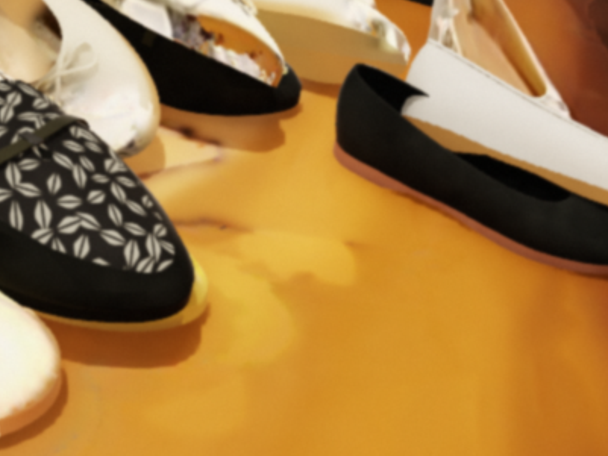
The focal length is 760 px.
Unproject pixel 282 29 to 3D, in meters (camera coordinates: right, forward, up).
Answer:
(-0.014, 0.557, 0.142)

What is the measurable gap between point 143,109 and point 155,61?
0.080 metres

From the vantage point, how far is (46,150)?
1.143ft

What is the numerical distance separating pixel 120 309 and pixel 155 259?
26mm

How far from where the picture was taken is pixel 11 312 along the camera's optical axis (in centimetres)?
34.0

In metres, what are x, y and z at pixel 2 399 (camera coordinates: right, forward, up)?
(-0.121, 0.317, -0.069)

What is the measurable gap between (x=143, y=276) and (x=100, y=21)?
0.651 feet

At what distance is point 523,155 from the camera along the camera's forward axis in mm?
493

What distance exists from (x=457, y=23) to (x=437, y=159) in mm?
197

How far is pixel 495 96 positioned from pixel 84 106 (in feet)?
0.835

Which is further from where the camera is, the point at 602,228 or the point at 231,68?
the point at 231,68

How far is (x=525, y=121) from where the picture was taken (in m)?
0.490

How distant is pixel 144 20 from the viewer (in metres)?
0.465

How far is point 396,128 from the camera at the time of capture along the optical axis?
0.484 m

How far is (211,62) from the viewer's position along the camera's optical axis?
523 mm

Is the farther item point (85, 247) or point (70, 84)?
point (70, 84)

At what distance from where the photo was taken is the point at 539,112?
0.490m

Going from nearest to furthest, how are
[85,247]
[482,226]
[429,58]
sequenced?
[85,247], [482,226], [429,58]

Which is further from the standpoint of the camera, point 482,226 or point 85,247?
point 482,226

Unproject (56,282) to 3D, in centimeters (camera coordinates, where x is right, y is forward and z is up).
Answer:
(-10.4, 33.3, -2.3)

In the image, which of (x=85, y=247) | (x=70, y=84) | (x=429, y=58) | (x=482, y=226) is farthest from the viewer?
(x=429, y=58)

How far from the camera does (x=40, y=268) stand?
1.091 ft
